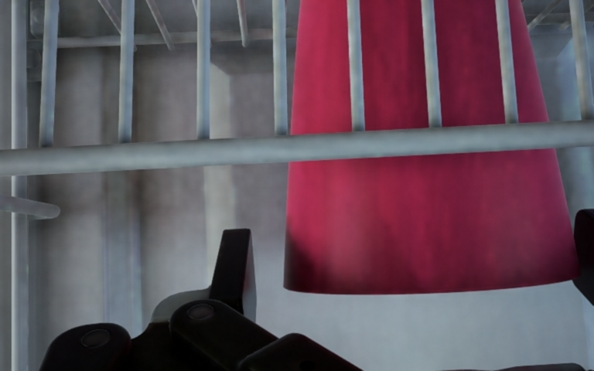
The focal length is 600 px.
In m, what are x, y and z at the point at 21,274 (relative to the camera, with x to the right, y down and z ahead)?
(-0.087, 0.028, 0.190)

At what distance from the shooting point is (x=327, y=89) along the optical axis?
0.466 ft

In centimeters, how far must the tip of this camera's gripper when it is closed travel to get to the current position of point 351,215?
4.4

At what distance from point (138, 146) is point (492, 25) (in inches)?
3.37

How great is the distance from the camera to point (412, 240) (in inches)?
4.95

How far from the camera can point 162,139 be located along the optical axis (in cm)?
23.2

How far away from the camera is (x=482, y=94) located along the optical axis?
5.19 inches

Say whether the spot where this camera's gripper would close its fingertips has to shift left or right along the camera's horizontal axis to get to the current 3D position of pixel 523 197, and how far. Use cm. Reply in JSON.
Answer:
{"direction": "right", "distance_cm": 1.8}

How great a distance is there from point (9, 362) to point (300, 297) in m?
0.105

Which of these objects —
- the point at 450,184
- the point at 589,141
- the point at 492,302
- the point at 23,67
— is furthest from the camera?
the point at 492,302

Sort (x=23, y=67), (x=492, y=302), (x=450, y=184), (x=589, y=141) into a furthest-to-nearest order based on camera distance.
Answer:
(x=492, y=302)
(x=23, y=67)
(x=450, y=184)
(x=589, y=141)

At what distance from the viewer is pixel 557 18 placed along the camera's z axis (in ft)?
0.733

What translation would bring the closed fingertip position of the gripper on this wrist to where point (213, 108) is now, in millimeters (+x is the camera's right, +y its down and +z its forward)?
(-62, -43, 59)

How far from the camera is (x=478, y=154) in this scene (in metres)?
0.128

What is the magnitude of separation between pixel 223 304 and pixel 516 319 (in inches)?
5.58

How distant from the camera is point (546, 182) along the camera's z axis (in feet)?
0.444

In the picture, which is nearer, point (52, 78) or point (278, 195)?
point (52, 78)

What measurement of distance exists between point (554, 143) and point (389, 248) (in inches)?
1.63

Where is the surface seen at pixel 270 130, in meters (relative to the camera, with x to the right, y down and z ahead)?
(-0.010, -0.021, 0.227)

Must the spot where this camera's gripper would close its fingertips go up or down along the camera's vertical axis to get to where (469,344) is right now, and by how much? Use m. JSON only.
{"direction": "down", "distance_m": 0.044}

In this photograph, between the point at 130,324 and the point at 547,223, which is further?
the point at 130,324

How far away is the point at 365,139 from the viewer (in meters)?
0.098

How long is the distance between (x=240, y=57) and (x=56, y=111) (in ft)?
0.234

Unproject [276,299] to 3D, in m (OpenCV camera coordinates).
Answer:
(-0.007, 0.041, 0.219)

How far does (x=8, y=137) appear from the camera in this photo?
0.731 ft

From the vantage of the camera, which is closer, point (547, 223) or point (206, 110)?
point (206, 110)

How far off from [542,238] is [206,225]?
131 millimetres
